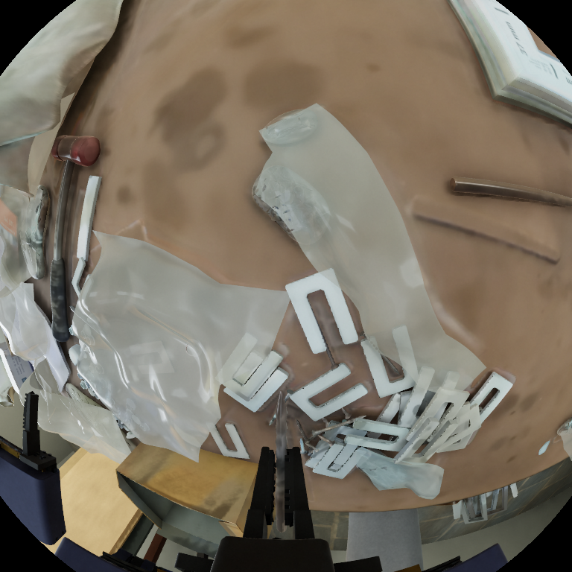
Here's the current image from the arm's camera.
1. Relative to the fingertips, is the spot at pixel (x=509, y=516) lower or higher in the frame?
Lower.
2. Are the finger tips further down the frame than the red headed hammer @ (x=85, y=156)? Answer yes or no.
Yes.
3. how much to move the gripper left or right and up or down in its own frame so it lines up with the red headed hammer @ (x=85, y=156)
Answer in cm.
Left 18.4 centimeters, up 19.0 centimeters.
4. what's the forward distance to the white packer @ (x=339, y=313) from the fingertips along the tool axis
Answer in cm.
6.2 centimeters.
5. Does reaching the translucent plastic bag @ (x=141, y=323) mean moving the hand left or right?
Left.
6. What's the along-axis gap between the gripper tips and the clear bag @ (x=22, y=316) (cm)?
10.2 centimeters.
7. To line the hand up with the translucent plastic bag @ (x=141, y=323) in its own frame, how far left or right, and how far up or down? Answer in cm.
Left 11.7 centimeters, up 3.6 centimeters.
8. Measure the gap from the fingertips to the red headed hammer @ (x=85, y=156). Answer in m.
0.281 meters.
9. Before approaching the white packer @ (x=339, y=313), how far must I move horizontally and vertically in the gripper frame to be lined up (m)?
Right 0.036 meters, up 0.056 meters.
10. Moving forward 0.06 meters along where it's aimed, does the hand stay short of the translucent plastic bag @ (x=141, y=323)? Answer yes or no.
Yes.
